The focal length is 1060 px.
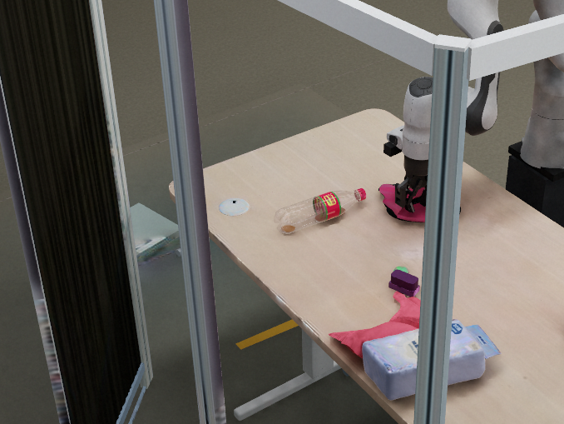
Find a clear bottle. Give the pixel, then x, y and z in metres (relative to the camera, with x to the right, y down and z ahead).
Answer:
[324,212], at (0.101, 0.002, 2.557)

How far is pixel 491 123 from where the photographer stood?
241.7 cm

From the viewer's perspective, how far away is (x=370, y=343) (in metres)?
2.116

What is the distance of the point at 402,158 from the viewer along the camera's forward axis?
2819mm

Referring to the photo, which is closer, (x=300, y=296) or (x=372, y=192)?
(x=300, y=296)

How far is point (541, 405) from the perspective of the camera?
2.082 metres

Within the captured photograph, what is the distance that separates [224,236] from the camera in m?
2.561

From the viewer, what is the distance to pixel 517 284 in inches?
93.80

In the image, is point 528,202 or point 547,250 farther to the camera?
point 528,202

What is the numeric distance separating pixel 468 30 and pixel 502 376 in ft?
2.514

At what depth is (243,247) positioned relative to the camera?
8.272 ft

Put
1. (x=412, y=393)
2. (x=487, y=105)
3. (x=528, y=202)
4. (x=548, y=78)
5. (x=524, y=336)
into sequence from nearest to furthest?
1. (x=412, y=393)
2. (x=524, y=336)
3. (x=487, y=105)
4. (x=548, y=78)
5. (x=528, y=202)

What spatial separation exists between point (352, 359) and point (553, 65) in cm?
95.9

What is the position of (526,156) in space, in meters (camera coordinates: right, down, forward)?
(0.635, -0.144, 2.757)

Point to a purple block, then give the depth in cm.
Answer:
(402, 282), 235.2 cm

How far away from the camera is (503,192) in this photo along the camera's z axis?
2.676 metres

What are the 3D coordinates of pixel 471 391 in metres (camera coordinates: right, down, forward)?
(0.376, 0.357, 2.116)

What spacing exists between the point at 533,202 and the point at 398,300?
0.647 m

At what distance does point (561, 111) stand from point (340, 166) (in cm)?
57.7
